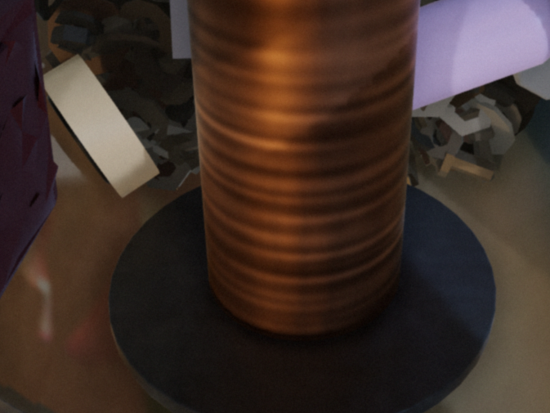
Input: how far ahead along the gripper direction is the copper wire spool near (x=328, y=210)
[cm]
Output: 1.5 cm
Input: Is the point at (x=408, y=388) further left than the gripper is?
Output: No
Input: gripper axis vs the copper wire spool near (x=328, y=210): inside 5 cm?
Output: Yes
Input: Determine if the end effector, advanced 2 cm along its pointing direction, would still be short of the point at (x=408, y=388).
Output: No
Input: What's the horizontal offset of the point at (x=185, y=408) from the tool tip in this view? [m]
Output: Left 0.016 m
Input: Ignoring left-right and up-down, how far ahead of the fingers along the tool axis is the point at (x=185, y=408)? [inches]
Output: 0.3 in
